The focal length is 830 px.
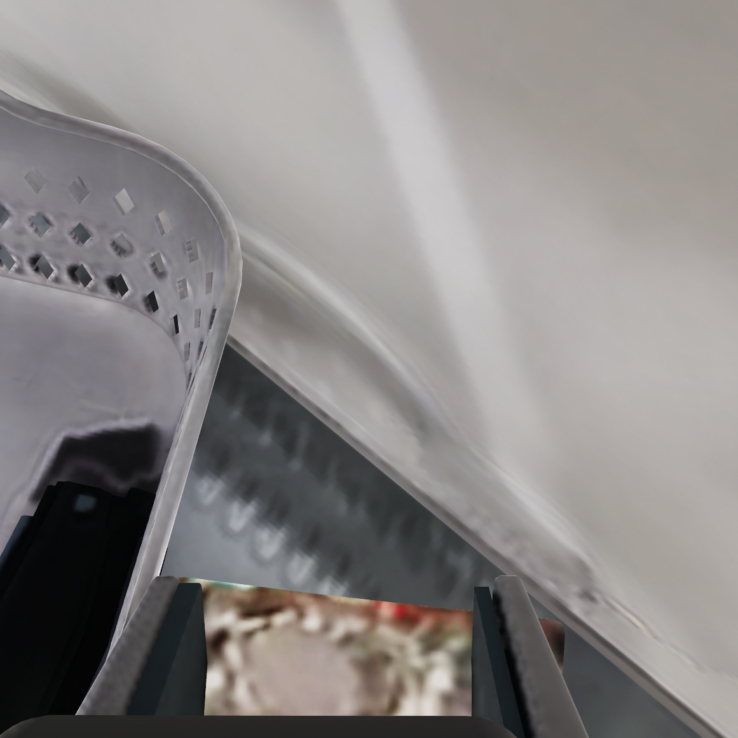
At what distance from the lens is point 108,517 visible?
22.4 centimetres

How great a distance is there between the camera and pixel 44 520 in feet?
0.715

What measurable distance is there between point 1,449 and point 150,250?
0.073 m

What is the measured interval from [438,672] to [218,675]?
0.032 m

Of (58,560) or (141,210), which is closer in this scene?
(58,560)

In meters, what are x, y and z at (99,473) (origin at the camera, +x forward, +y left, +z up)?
(0.244, 0.080, -0.031)

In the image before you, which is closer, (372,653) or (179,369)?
(372,653)

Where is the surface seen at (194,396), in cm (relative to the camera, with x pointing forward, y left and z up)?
(18.5, 3.9, -0.6)

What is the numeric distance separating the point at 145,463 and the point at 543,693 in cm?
17.9

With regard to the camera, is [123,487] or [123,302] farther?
[123,302]

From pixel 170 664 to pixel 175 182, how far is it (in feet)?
0.503

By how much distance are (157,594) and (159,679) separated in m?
0.017

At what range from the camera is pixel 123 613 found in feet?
0.629

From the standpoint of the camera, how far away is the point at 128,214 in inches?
9.44

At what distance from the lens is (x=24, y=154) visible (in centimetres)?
22.7

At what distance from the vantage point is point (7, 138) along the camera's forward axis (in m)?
0.223

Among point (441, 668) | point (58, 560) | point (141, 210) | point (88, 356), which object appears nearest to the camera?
point (441, 668)

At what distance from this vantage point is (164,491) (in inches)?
6.82

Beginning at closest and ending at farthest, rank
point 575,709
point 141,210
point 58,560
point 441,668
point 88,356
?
point 575,709 → point 441,668 → point 58,560 → point 141,210 → point 88,356

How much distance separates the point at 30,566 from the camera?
209mm

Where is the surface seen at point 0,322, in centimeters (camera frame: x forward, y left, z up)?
(26.2, 11.7, 1.5)

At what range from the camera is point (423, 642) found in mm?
119

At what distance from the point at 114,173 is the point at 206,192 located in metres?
0.032
